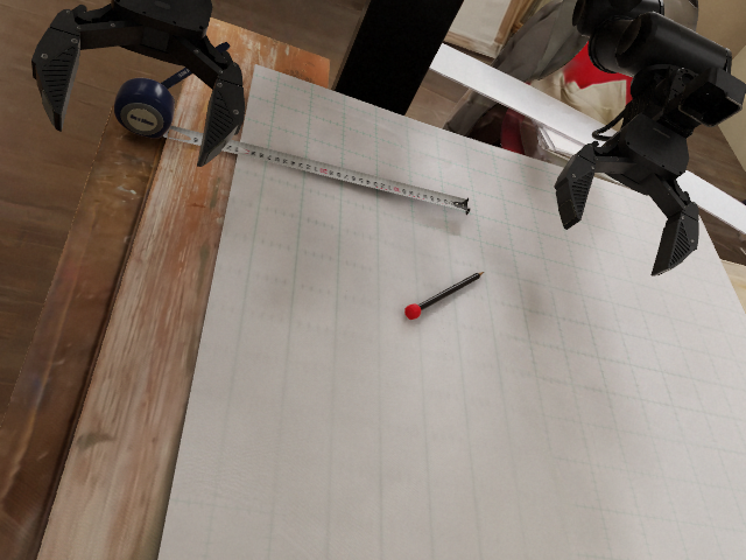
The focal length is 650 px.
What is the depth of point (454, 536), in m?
0.595
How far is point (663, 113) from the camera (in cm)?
72.5
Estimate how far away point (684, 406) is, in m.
0.819
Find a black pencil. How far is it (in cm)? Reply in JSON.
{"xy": [470, 280], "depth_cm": 80.0}
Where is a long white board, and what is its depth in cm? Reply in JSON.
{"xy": [565, 124], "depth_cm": 155.3}
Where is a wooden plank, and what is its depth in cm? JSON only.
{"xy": [114, 480], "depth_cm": 51.7}
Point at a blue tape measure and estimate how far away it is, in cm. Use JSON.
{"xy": [138, 113], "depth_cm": 72.0}
